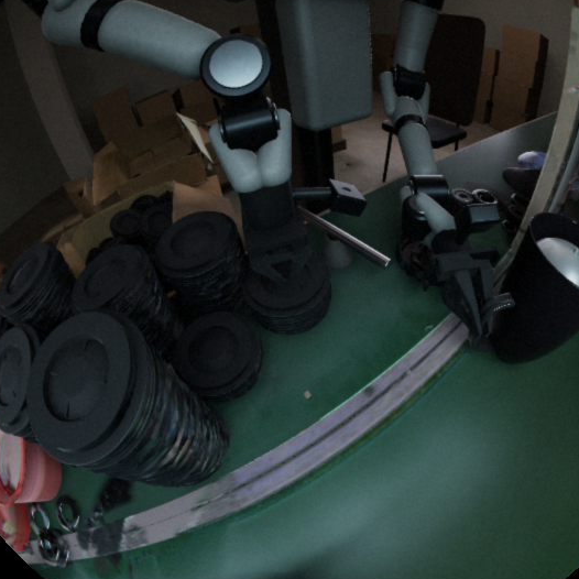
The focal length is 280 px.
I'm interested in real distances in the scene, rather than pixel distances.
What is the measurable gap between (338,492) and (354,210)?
32.4 cm

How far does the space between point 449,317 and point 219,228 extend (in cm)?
35.4

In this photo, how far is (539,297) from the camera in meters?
0.193

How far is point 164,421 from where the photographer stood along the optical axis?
17.8 cm

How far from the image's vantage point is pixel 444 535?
192mm

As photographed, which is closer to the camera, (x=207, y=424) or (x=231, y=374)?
(x=207, y=424)

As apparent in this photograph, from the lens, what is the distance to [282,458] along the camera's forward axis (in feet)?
0.942

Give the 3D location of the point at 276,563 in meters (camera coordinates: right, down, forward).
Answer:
(-0.020, 0.311, 0.208)

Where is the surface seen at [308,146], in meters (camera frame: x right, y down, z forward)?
(0.043, -0.340, 0.606)

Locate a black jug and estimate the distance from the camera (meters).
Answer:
[537, 296], 0.196 meters

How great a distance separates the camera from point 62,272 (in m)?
0.283

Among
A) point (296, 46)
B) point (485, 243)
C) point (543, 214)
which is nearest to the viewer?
point (543, 214)

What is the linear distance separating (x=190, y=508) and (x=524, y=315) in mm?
440

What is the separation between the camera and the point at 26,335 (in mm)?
202

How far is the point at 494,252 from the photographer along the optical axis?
285mm

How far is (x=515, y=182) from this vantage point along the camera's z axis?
52.4cm

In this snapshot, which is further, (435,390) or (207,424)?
(435,390)

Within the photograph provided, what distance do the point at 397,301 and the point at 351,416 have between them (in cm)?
18.9
